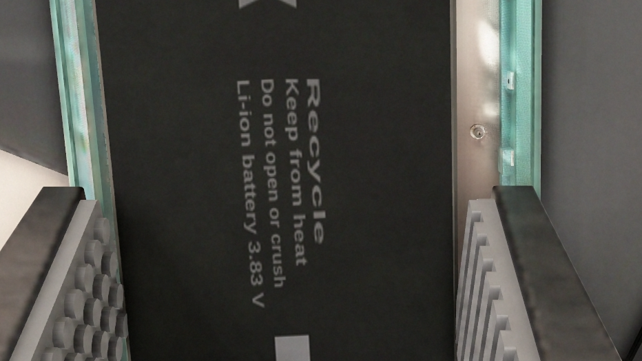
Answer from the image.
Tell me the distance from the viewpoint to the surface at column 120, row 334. 0.099 m from the camera.
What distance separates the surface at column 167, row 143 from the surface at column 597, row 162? It's about 0.073 m.
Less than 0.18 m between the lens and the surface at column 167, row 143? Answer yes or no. yes
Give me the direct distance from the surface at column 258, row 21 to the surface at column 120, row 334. Straight line: 0.043 m.
